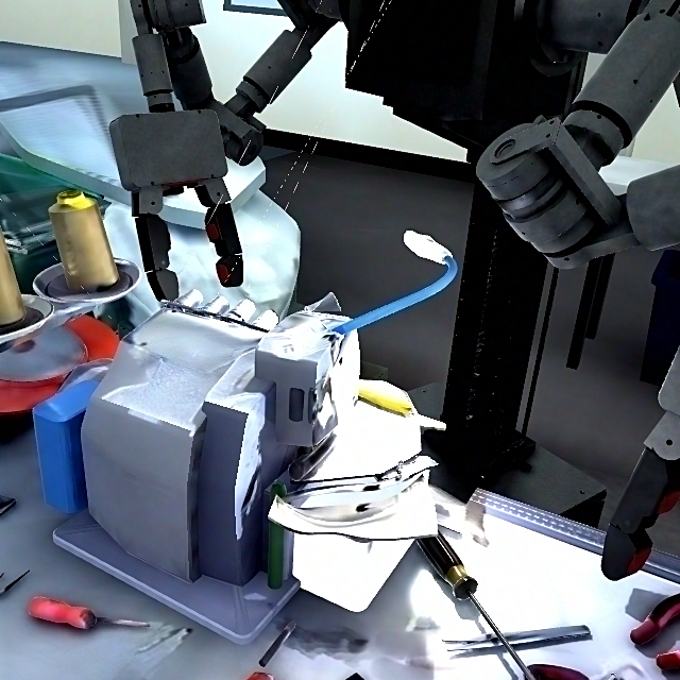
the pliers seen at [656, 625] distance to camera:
0.733 m
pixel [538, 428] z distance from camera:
2.504 m
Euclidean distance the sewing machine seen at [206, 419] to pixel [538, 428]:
1.992 m
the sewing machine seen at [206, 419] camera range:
0.689 m
